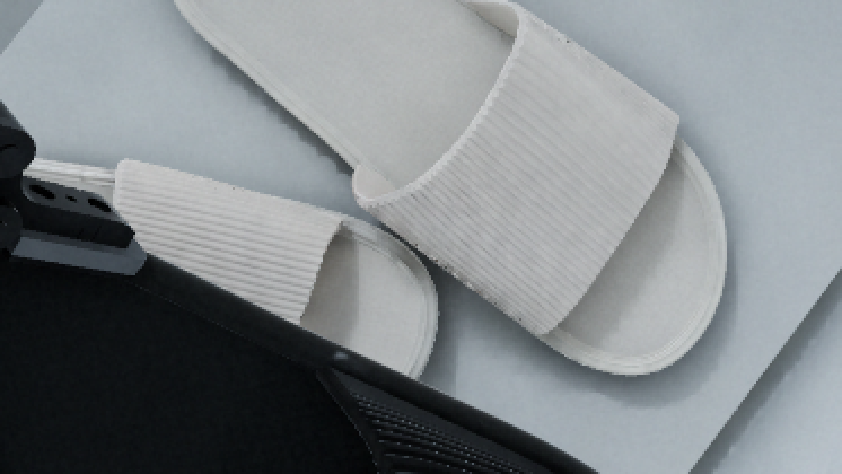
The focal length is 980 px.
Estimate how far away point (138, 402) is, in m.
0.27
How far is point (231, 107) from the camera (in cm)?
39.1
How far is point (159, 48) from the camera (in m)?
0.39
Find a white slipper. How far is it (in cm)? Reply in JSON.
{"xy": [545, 154], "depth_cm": 33.7}
